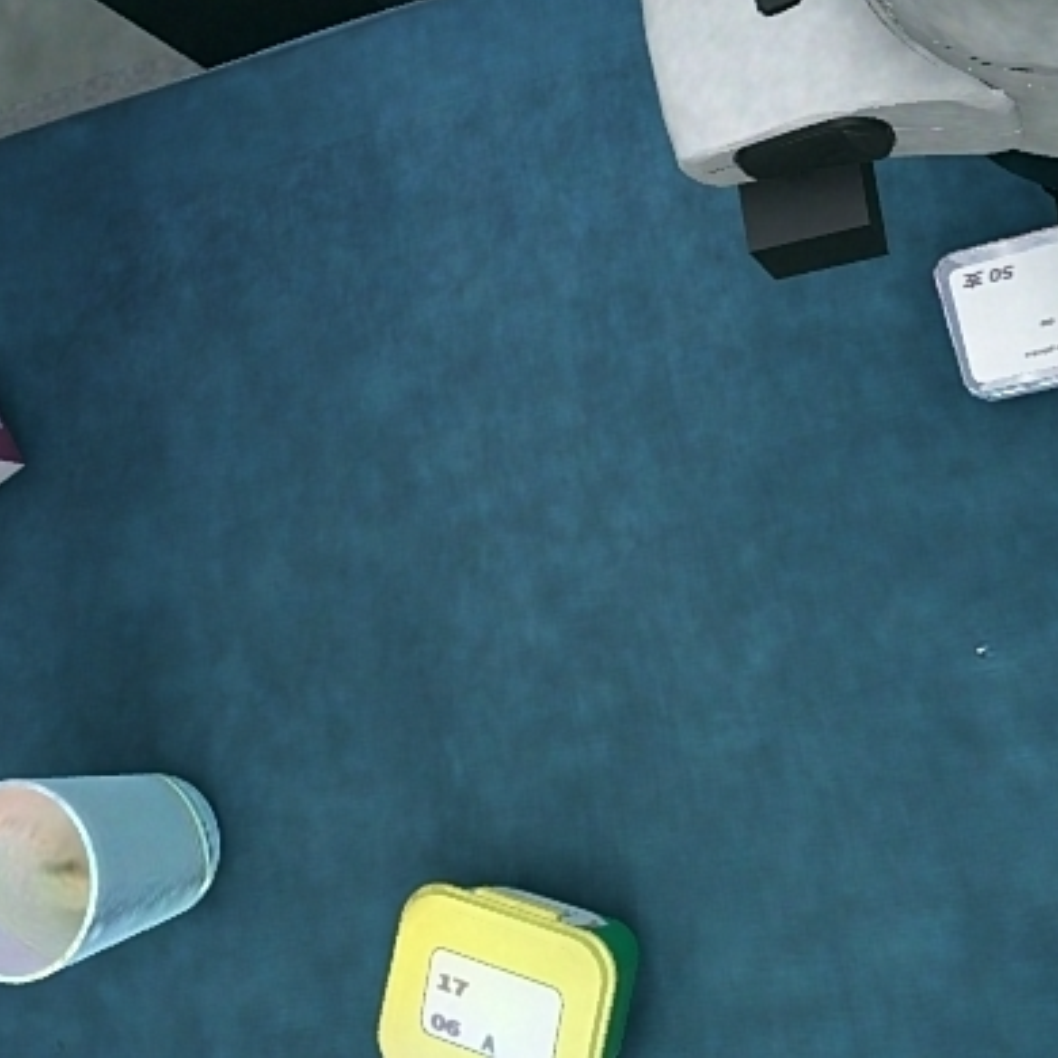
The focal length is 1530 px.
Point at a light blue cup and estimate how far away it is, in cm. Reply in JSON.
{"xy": [31, 910], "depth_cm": 65.9}
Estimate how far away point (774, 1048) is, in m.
0.608
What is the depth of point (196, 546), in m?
0.717
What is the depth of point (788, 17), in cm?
28.2
